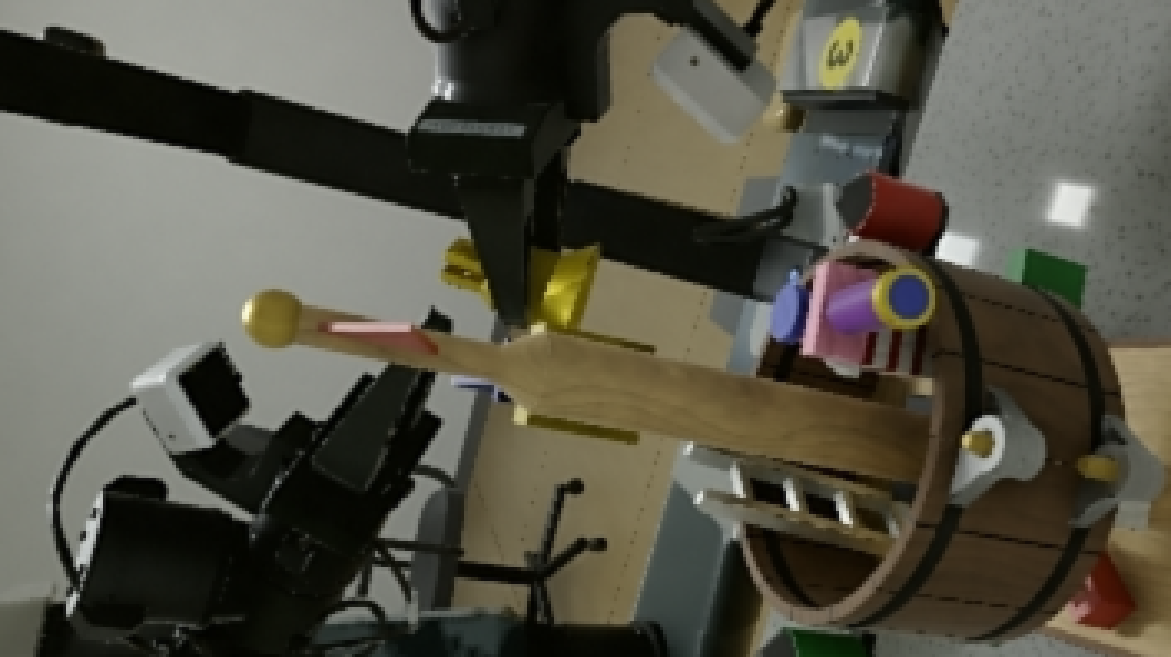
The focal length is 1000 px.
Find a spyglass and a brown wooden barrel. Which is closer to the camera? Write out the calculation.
Spyglass: at (910, 306), depth ≈ 19.6 cm
Brown wooden barrel: at (1026, 542), depth ≈ 23.8 cm
Compare the depths: 19.6 < 23.8
Answer: spyglass
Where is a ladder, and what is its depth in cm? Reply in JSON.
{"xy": [731, 506], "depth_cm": 27.0}
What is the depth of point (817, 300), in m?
0.226
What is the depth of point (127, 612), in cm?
47.0
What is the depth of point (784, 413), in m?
0.255
